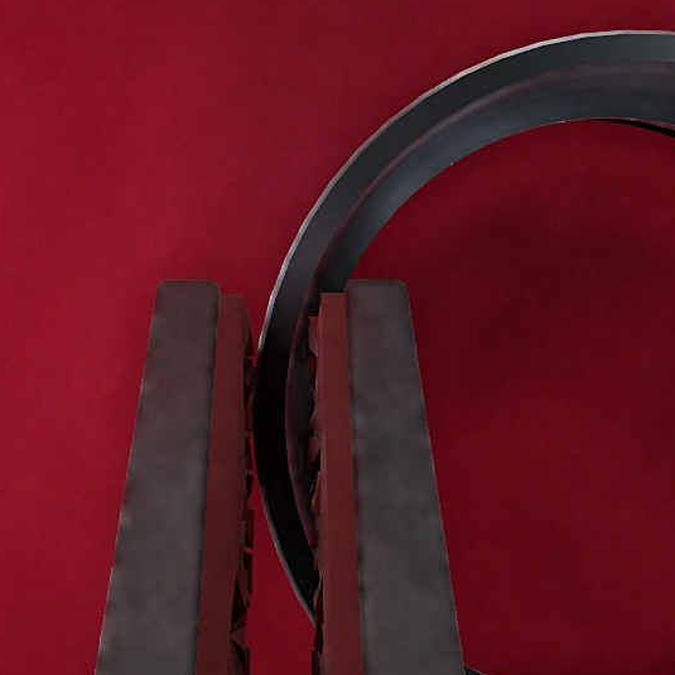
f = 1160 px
Please tell me the depth of point 226,96 as seen from the camera. Use millimeters.
=> 145 mm
Give the depth of point 622,365 relative to the camera. Use millimeters.
=> 144 mm
From where this photo was taken, how far away is point 290,28? Use millimeters.
=> 145 mm
